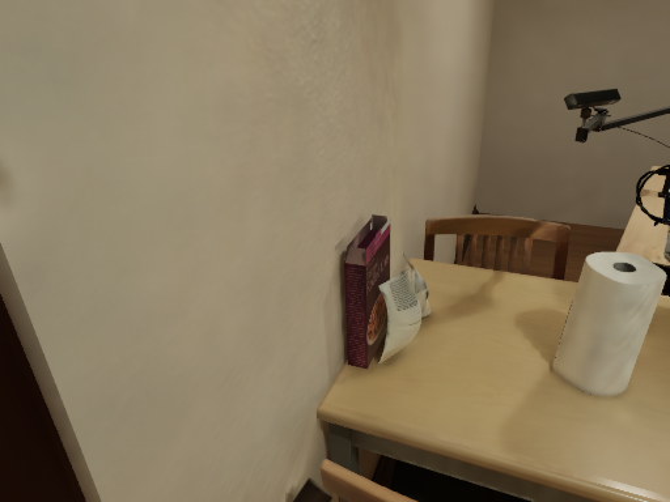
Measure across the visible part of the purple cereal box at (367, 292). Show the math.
True size ≈ 34.2 cm
Edges: (367, 222), (367, 368)
Size in pixels = 368 − 222 = 146 px
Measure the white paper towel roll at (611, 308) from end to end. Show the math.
True size ≈ 30.8 cm
Edges: (584, 392), (630, 253)
Size in pixels = √((630 − 584)² + (392 − 253)²) = 146 px
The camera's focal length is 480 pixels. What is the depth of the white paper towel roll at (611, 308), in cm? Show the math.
Depth = focal length × true size / size in pixels = 480 × 30.8 / 146 = 101.3 cm
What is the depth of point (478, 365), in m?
1.13
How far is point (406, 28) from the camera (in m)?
1.30
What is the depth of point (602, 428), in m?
0.95
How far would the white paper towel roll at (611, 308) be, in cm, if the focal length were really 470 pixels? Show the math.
Depth = focal length × true size / size in pixels = 470 × 30.8 / 146 = 99.2 cm
